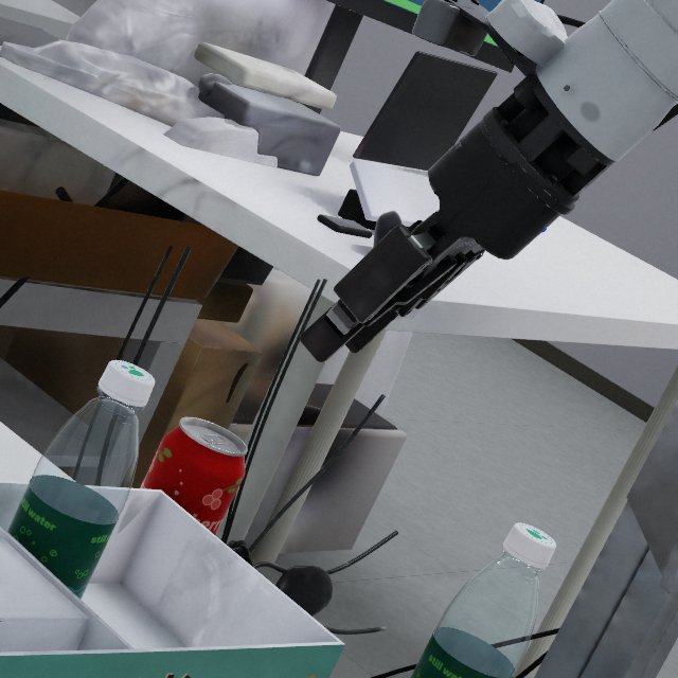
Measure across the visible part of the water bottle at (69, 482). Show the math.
Actual size ~ 6.0 cm
Opposite edges: (36, 467), (123, 507)
Size in pixels = sqrt((123 - 36)**2 + (507 - 467)**2) = 96 px
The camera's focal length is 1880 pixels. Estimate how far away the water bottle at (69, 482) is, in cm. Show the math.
Distance from the camera = focal length * actual size / size in pixels = 1880 * 6.0 / 96 = 117.5 cm
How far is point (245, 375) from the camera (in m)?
2.814
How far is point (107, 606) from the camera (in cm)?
130.1
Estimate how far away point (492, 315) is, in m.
1.868
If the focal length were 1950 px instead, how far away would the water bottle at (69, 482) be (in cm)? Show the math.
Distance from the camera = focal length * actual size / size in pixels = 1950 * 6.0 / 96 = 121.9 cm
